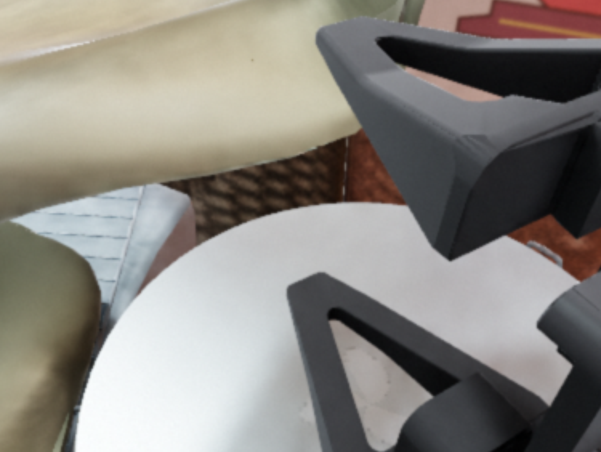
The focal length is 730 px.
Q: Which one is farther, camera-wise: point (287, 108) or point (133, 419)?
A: Point (133, 419).
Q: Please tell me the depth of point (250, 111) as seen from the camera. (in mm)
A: 231 millimetres.
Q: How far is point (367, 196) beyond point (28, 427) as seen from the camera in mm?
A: 260 millimetres.
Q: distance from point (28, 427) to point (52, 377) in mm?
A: 38 millimetres.
